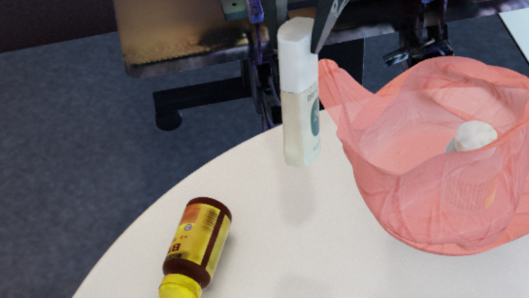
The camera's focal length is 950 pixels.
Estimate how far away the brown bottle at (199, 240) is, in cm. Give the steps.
Actual size: about 4.9 cm
Edge pixels: (175, 231), (222, 249)
Apparent size = sqrt((222 - 175)^2 + (249 - 231)^2) = 50 px
Depth = focal length * actual size / apparent size = 950 * 4.9 / 50 = 93.1 cm
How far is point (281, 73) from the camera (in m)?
0.749
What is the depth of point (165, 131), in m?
2.544
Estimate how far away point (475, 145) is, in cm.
91.0
